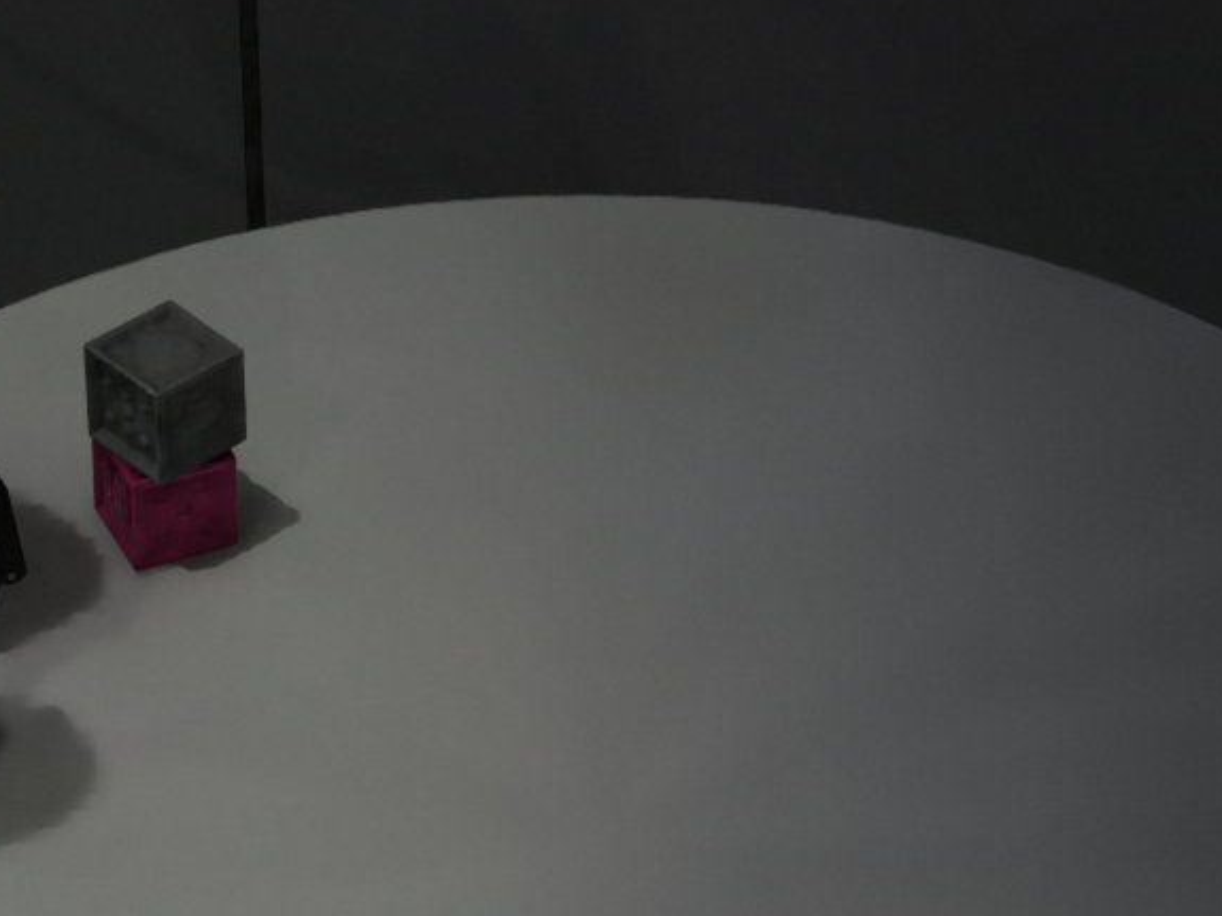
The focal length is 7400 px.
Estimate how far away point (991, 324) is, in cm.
368.7
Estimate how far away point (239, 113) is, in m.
4.561
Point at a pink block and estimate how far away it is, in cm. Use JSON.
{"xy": [175, 513], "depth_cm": 351.1}
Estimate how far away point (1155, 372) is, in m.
3.659
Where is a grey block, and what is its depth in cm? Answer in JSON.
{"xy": [171, 360], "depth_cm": 347.3}
